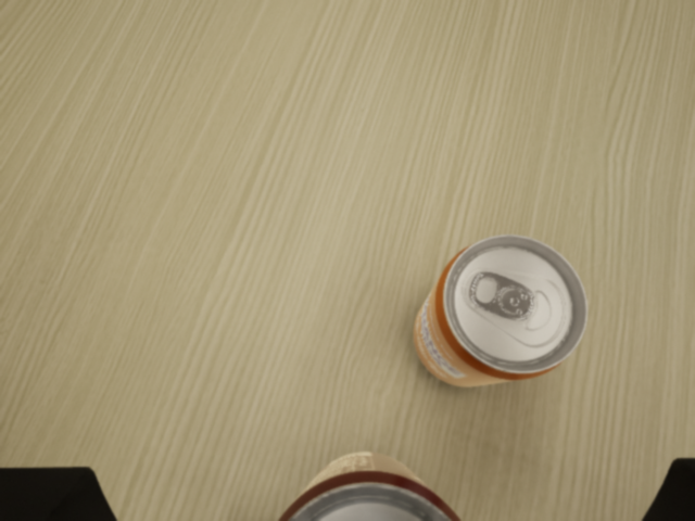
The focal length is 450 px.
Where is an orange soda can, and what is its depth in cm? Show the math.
Pixel: (506, 303)
Edge pixels: (489, 237), (508, 381)
Apparent size = √((508 − 489)² + (381 − 237)²) = 145 px
Actual size ≈ 5.6 cm
Depth = focal length × actual size ÷ apparent size = 450 × 5.6 ÷ 145 = 17.4 cm
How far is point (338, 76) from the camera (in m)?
0.331
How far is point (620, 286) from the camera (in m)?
0.277
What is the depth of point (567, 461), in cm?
24.9
